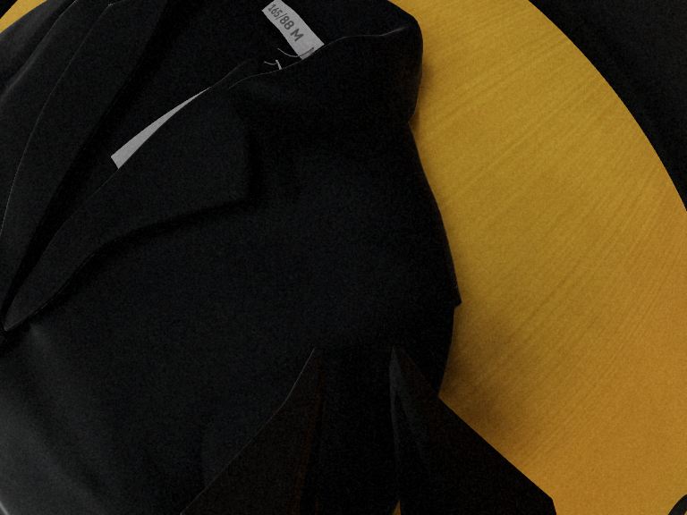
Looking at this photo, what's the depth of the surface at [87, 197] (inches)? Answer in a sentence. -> Looking through the camera, the surface at [87, 197] is about 6.4 inches away.
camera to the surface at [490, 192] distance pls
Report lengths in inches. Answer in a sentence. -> From where the picture was taken, the surface at [490, 192] is about 6.7 inches away.
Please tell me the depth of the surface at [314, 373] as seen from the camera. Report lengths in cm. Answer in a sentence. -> Relative to the camera, the surface at [314, 373] sits at a depth of 9.2 centimeters.
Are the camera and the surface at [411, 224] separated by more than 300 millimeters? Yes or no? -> No.
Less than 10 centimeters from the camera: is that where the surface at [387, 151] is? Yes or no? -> No.
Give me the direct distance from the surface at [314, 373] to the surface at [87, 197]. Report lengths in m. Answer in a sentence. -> The surface at [314, 373] and the surface at [87, 197] are 0.185 meters apart.
